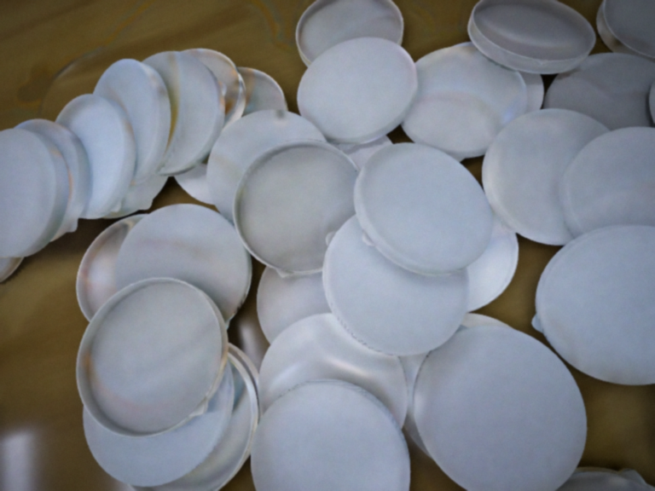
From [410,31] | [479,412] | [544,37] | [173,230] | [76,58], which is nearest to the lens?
[479,412]

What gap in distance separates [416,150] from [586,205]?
0.207 ft

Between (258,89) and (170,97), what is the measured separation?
0.042 metres

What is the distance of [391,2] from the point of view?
0.628 ft

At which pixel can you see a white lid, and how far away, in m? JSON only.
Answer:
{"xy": [118, 144], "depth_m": 0.154}

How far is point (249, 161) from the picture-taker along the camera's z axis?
0.159 m

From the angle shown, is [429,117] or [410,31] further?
[410,31]

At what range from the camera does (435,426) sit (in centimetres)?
12.5

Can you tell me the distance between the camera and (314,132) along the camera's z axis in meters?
0.158

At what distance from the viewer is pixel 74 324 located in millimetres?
166

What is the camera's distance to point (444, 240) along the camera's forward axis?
13.3 centimetres

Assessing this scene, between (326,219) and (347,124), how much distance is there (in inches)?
1.75

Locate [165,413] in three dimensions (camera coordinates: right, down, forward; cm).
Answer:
(-5.6, 5.8, 13.0)

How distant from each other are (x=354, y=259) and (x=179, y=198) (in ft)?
0.322

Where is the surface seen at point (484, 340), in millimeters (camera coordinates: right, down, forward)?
(55, 33, 131)

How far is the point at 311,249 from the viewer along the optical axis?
0.488ft

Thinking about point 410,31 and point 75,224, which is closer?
point 75,224

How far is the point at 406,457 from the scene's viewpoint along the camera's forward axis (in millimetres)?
120
